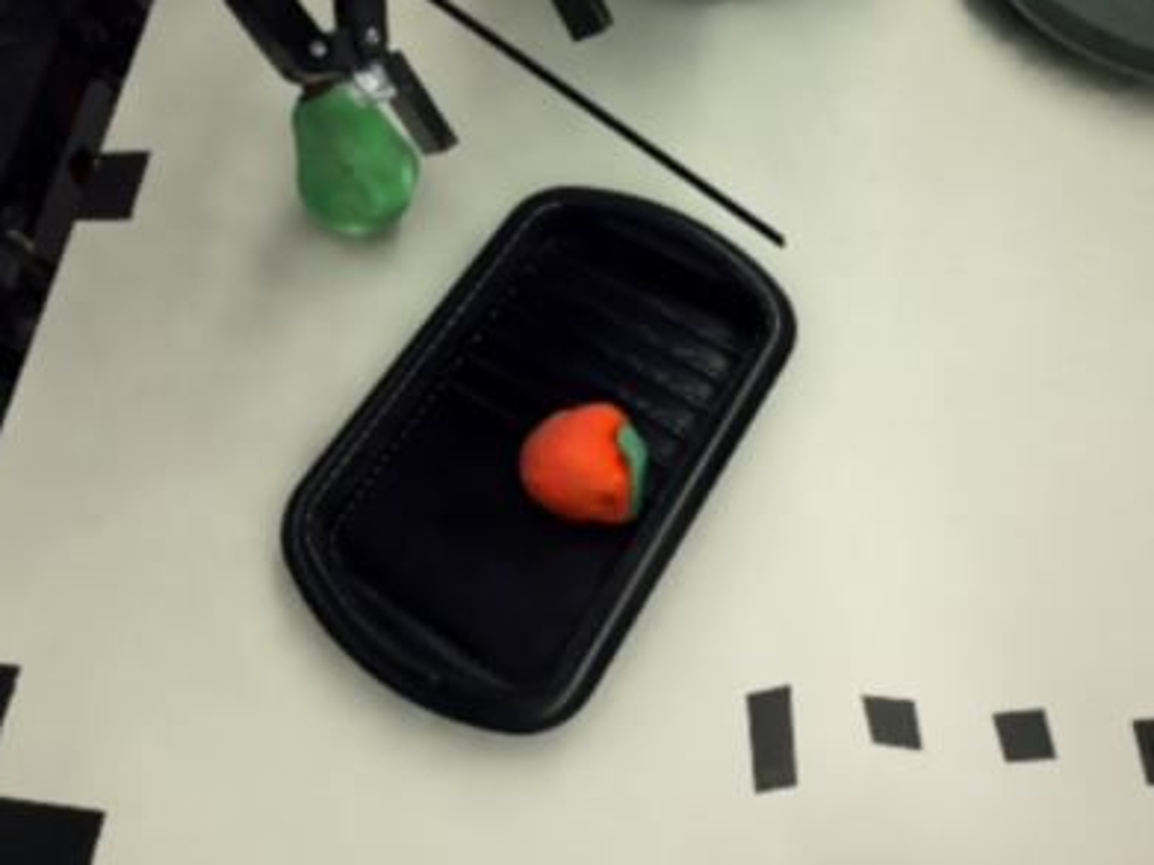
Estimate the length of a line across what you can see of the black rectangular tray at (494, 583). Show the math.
Actual span ≈ 25.6 cm
Edge pixels: (387, 687), (669, 206)
Apparent span = √((669 - 387)² + (687 - 206)²) = 558 px
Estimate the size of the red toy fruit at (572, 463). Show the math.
Actual span ≈ 5.4 cm
Edge pixels: (519, 463), (646, 463)
Apparent span = 646 - 519 = 127 px
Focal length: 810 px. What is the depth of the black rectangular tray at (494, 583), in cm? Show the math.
Distance = focal length × actual span / apparent span = 810 × 25.6 / 558 = 37.2 cm
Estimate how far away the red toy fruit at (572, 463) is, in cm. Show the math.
Distance = focal length × actual span / apparent span = 810 × 5.4 / 127 = 34.4 cm
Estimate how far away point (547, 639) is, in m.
0.350
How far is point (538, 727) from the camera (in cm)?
31.1
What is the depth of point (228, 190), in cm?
47.3
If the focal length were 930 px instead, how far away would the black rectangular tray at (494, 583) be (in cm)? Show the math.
Distance = focal length × actual span / apparent span = 930 × 25.6 / 558 = 42.7 cm
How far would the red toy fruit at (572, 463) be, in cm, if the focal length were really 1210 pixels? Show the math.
Distance = focal length × actual span / apparent span = 1210 × 5.4 / 127 = 51.4 cm
